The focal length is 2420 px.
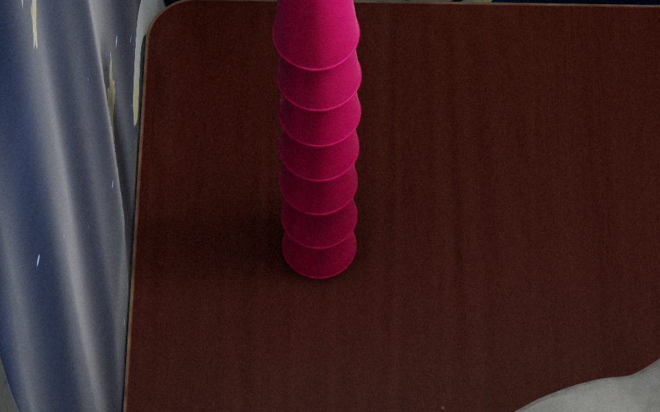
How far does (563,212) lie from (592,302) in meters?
0.083

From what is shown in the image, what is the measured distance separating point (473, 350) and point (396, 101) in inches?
9.17

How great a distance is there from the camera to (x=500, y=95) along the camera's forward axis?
2.007 meters

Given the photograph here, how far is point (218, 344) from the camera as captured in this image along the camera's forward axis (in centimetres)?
190.0

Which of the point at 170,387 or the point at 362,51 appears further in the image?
the point at 362,51

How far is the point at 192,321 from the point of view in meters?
1.910

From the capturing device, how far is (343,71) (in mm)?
1665

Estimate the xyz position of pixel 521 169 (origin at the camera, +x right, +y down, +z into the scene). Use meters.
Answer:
(0.156, -0.030, 1.974)

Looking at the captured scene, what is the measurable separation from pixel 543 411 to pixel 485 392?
202mm

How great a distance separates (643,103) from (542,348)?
0.242 metres

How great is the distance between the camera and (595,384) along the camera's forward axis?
167.9cm

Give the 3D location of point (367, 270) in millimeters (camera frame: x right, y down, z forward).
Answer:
(30, 52, 1931)

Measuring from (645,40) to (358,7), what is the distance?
0.796 feet

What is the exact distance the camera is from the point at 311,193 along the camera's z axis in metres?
1.806

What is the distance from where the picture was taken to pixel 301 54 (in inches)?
64.25

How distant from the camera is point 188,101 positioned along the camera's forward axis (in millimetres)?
2003

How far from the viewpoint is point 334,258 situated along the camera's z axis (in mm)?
1908

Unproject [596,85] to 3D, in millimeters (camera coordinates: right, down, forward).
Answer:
(221, -100, 2011)

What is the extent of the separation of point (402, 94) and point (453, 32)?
0.245 feet
